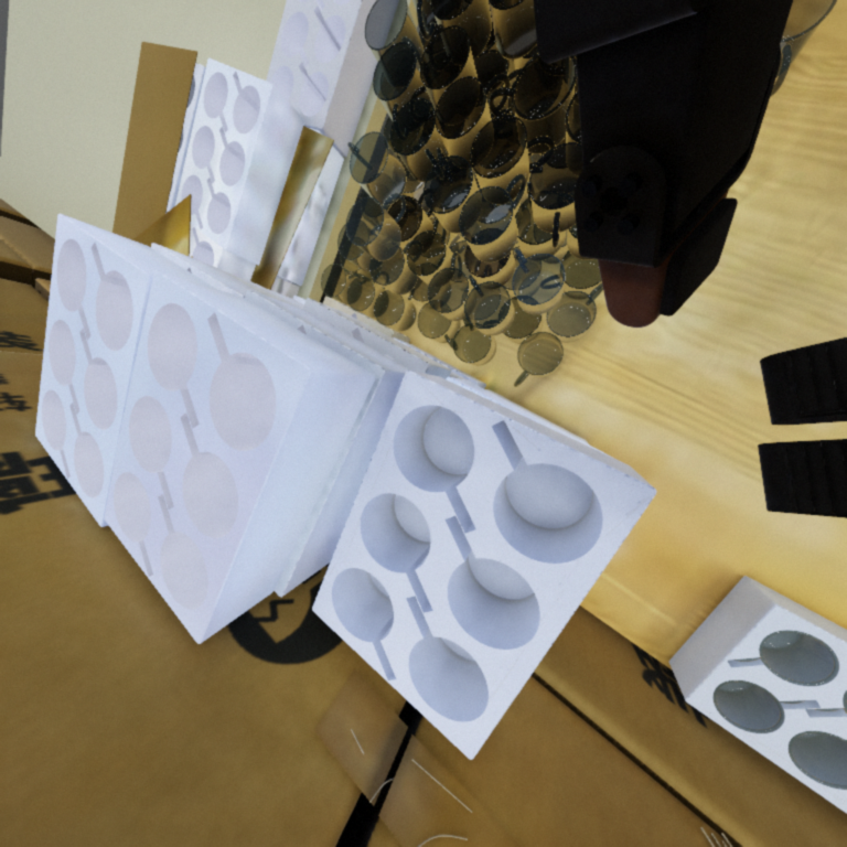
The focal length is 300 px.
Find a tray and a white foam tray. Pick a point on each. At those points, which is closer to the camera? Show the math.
Tray: pixel (221, 172), depth ≈ 44.4 cm
White foam tray: pixel (539, 515), depth ≈ 21.3 cm
Depths: 21.3 < 44.4
Closer to the camera: white foam tray
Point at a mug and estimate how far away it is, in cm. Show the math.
Pixel: (374, 221)
Edges: (346, 221), (400, 228)
Apparent span = √((400 - 346)² + (228 - 221)²) = 54 px
True span ≈ 6.7 cm
Depth = focal length × true span / apparent span = 300 × 6.7 / 54 = 37.2 cm
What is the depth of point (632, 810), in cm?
23.8
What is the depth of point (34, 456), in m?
0.278
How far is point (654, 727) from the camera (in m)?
0.308
